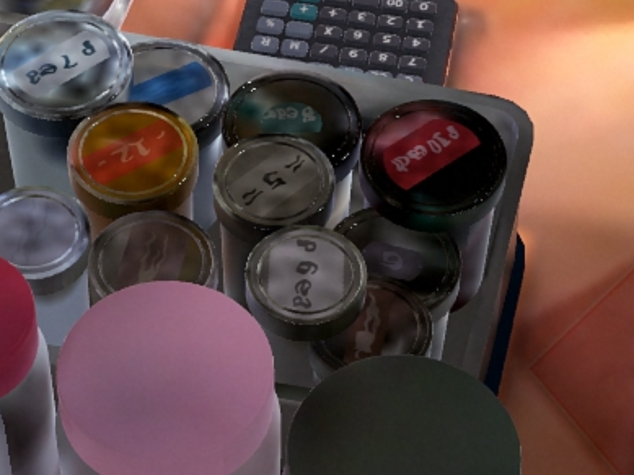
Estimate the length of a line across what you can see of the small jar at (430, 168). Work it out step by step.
True span ≈ 8.2 cm
Opposite edges: (386, 112), (488, 241)
Span in pixels = √((488 - 386)² + (241 - 112)²) = 164 px
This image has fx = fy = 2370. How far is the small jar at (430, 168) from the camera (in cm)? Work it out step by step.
Distance from the camera = focal length · true span / span in pixels = 2370 · 8.2 / 164 = 118.5 cm
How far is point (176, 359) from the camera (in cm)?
96.7
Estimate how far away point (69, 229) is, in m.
1.10
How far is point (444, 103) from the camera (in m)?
1.17
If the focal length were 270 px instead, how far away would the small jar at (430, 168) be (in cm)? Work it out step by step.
Distance from the camera = focal length · true span / span in pixels = 270 · 8.2 / 164 = 13.5 cm
